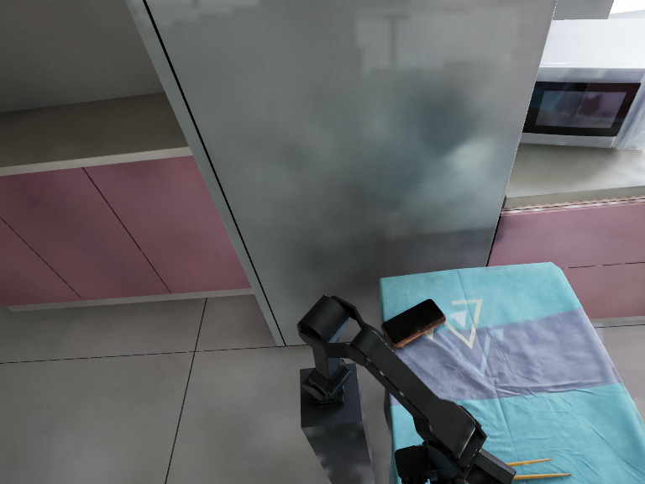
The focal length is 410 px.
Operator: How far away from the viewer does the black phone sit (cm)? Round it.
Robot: About 105 cm.
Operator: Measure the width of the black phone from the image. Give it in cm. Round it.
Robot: About 8 cm across.
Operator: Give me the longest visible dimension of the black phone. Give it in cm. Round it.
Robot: Around 16 cm, longest side.
